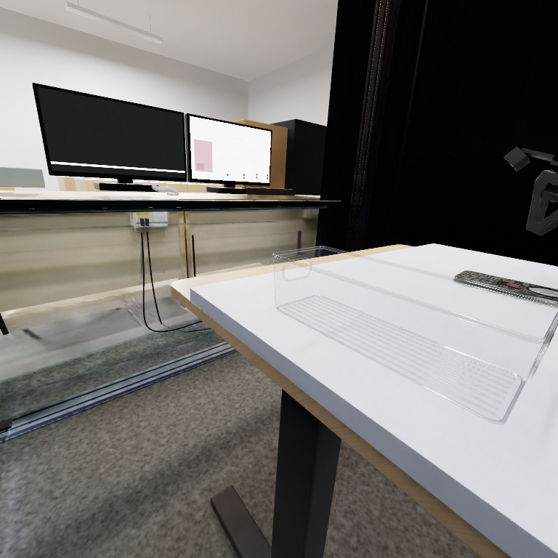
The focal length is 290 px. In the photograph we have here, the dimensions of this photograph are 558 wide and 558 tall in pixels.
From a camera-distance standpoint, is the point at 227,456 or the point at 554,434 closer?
the point at 554,434

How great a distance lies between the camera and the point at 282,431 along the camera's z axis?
1.255 feet

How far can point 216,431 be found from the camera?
0.880 m

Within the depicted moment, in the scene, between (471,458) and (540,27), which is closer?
(471,458)

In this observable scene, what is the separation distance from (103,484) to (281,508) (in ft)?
1.824

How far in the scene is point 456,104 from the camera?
1414 millimetres

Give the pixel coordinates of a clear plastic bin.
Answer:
[347,296]

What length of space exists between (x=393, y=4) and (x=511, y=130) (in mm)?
792

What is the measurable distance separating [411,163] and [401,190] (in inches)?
6.04

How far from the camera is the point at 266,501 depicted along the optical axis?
69.3cm

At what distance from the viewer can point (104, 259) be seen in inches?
53.14

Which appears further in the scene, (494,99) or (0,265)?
(494,99)

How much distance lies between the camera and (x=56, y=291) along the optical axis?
4.116ft

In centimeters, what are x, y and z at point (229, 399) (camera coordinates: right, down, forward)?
(-17.3, 42.4, 101.2)

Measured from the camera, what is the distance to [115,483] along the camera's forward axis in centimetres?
71.5

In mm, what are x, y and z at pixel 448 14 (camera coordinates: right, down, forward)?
(835, -1300, 1412)

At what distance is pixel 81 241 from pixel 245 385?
0.956 metres

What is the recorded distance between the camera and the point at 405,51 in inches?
60.14
